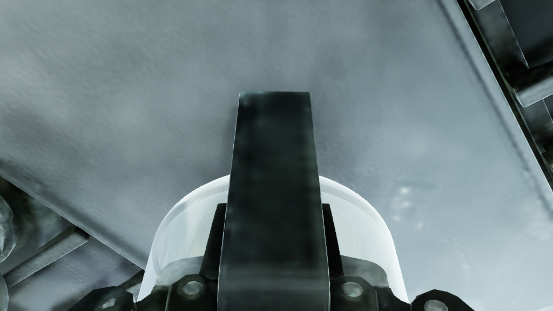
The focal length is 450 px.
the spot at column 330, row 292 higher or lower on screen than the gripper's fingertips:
lower
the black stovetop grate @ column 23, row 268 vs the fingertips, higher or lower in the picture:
lower
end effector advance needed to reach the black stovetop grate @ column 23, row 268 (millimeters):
96
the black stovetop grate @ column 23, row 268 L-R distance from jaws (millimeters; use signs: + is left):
159
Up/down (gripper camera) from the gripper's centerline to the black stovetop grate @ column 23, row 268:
down
